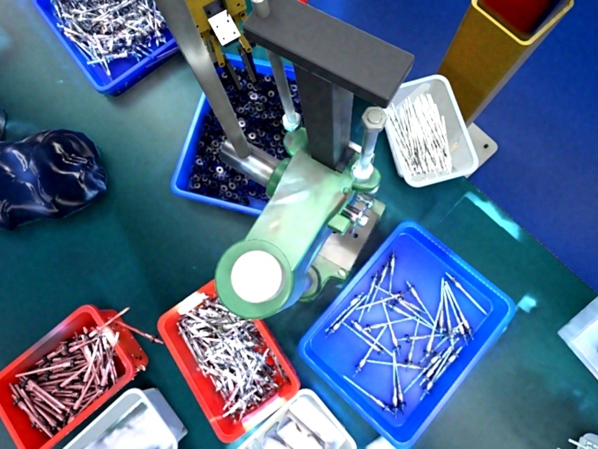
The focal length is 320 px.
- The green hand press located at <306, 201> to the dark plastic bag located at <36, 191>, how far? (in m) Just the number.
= 0.621
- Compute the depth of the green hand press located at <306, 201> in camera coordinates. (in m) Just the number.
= 0.242
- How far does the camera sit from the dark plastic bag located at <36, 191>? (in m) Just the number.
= 0.617
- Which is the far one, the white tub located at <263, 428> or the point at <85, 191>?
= point at <85, 191>
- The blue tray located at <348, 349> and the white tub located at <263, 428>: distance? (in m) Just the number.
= 0.180
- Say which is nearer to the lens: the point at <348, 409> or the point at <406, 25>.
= point at <348, 409>
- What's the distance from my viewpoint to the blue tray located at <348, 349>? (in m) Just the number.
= 0.549
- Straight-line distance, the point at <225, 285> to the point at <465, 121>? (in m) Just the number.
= 0.983
